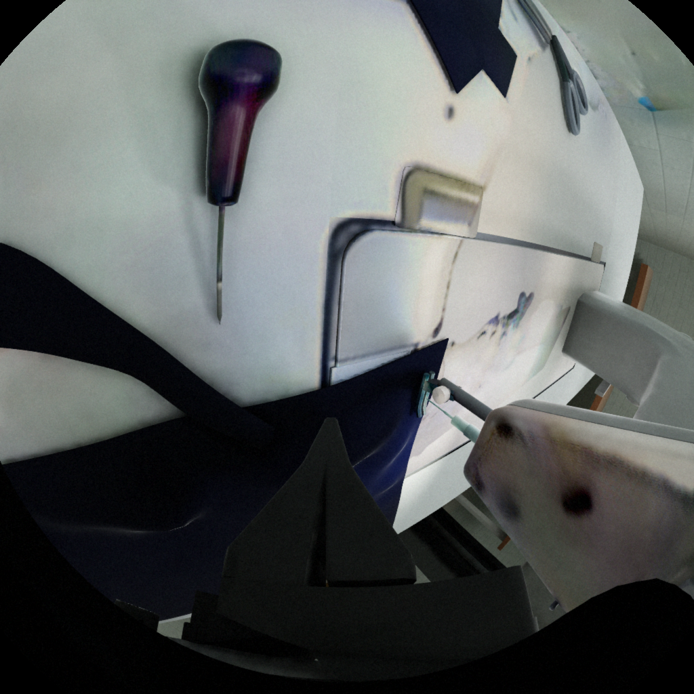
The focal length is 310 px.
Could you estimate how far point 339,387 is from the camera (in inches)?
5.63

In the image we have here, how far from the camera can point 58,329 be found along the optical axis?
2.66 inches

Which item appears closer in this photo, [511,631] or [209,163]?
[511,631]

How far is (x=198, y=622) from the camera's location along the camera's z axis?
0.07 m

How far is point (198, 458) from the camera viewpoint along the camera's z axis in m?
0.11

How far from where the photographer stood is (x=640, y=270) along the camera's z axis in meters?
0.96

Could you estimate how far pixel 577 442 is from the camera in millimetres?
81

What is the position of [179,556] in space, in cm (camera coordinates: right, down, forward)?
(-9.9, 12.5, 13.4)

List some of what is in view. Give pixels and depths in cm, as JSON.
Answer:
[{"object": "dark handled screwdriver", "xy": [230, 74], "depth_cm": 5.2}, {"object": "scissors", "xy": [575, 87], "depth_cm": 14.4}, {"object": "sewing machine plate", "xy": [360, 366], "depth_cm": 14.8}]

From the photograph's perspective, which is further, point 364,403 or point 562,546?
point 364,403

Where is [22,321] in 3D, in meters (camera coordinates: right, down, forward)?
(-0.105, -0.008, 0.059)

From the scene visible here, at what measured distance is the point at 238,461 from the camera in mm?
119

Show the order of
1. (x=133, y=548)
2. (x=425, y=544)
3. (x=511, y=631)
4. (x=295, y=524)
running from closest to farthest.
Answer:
1. (x=511, y=631)
2. (x=295, y=524)
3. (x=133, y=548)
4. (x=425, y=544)

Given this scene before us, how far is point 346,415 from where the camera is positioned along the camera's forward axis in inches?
5.82

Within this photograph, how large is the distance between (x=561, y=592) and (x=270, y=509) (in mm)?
132

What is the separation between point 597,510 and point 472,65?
0.21 meters

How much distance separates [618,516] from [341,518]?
3.76 inches

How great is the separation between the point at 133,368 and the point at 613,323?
0.42 meters
